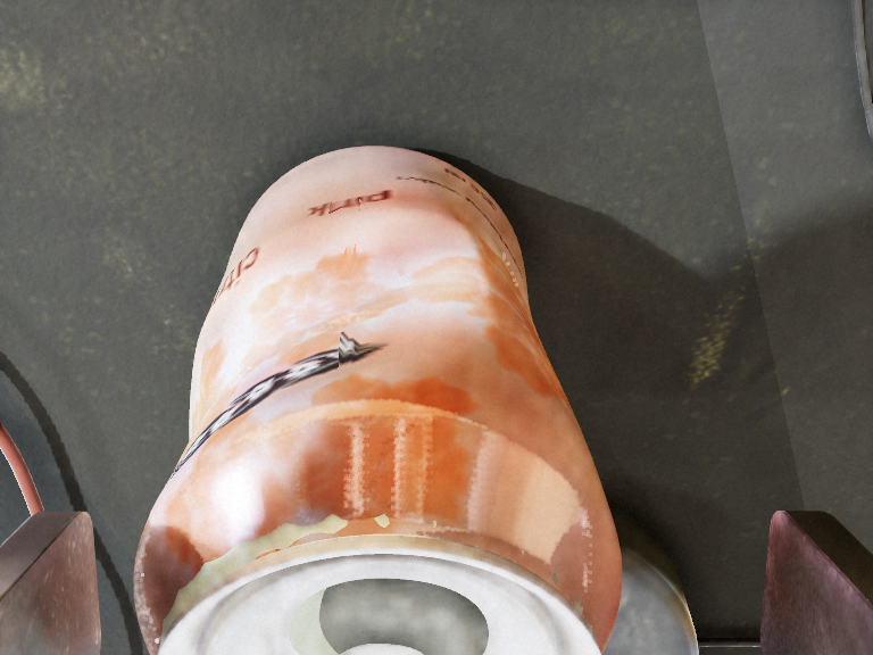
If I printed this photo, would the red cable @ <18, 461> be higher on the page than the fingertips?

Yes.

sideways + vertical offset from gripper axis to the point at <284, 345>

The move is 0.8 inches left and 1.1 inches up.

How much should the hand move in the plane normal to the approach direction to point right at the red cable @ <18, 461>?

In the end effector's frame, pointing the fingers straight at the red cable @ <18, 461> calls for a shift of 4.1 inches left and 1.0 inches down.

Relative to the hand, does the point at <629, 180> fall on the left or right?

Looks like right.

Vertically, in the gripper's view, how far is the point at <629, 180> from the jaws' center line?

1.8 inches up relative to the gripper axis.

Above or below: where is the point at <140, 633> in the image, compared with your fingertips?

In the image, the point at <140, 633> is below the fingertips.

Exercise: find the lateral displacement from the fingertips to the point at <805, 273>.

Something like 3.4 inches right.

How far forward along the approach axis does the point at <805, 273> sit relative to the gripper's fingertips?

Estimated 3.5 inches.

